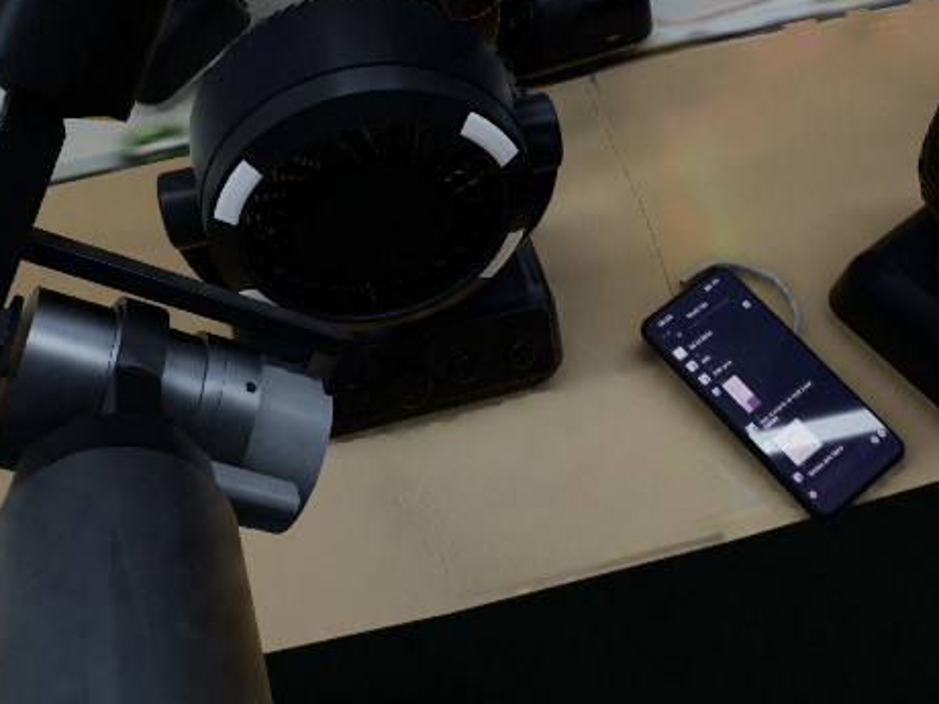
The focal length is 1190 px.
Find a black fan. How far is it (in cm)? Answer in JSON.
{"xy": [294, 107], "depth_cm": 56.0}
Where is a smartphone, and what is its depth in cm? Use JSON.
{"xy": [795, 423], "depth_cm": 72.5}
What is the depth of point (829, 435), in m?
0.722
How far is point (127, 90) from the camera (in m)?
0.370
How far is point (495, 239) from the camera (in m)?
0.649
